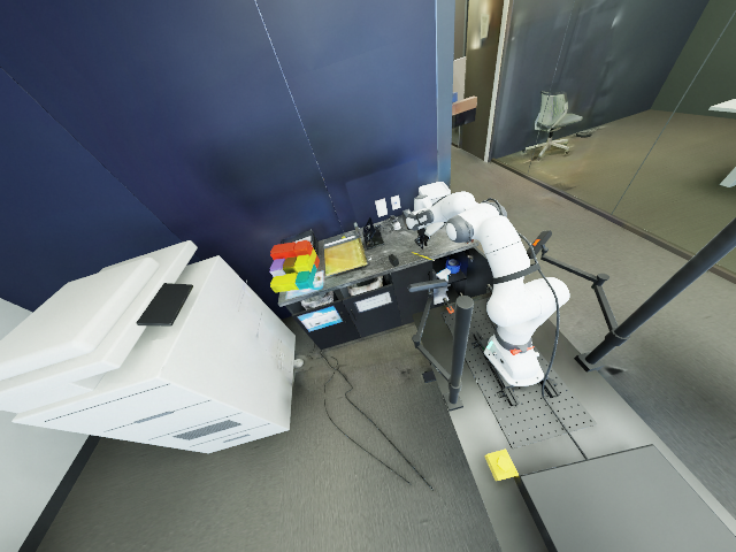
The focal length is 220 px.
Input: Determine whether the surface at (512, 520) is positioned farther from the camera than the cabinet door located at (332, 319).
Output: No
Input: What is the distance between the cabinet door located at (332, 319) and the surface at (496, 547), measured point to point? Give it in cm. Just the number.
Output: 156
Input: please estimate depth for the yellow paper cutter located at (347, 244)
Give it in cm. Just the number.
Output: 173
